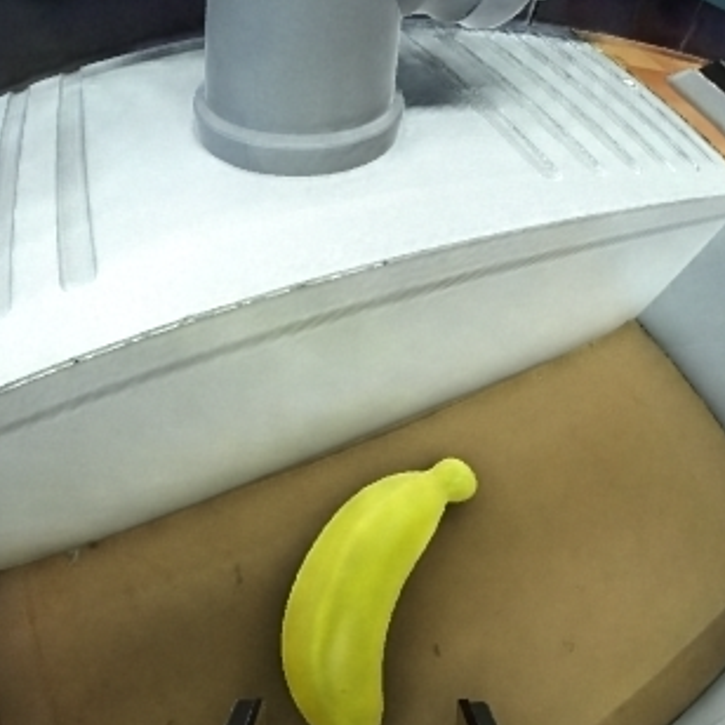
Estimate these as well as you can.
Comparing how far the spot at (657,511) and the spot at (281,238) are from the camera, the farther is the spot at (657,511).
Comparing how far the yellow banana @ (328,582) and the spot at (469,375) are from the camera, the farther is the spot at (469,375).
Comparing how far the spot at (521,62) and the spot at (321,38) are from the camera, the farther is the spot at (521,62).
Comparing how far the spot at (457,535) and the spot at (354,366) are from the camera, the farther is the spot at (457,535).
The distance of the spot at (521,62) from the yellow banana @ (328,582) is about one hundred eighty-three millimetres.
